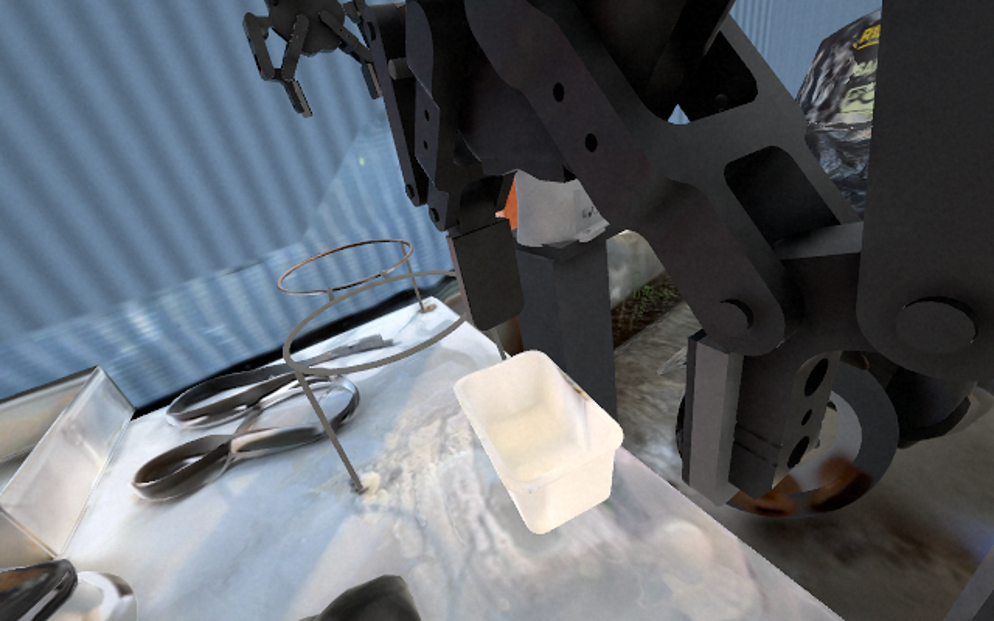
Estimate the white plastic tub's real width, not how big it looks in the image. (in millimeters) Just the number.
87

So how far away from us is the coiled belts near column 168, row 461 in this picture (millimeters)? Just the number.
401

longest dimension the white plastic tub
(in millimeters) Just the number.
134

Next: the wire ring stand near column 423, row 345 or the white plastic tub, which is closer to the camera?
wire ring stand

